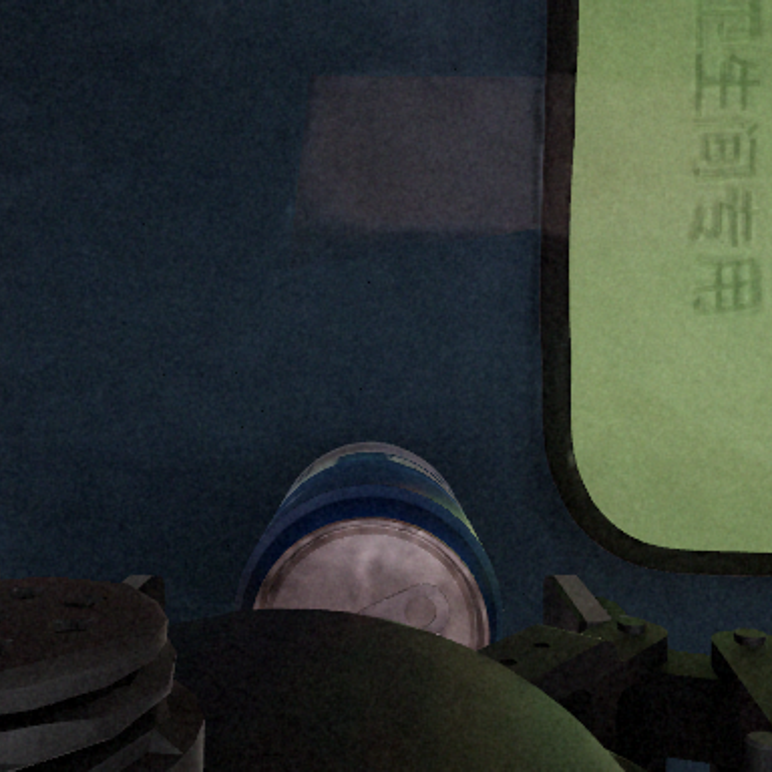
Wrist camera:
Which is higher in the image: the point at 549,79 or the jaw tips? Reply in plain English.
The point at 549,79 is higher in the image.
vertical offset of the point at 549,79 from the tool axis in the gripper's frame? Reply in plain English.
15.3 centimetres up.
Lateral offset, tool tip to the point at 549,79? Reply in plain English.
Something like 6.2 centimetres right.
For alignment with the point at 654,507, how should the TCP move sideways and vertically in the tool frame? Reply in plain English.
It needs 10.0 centimetres right and 0.6 centimetres up.
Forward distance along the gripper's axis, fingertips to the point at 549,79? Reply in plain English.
10.1 centimetres ahead.
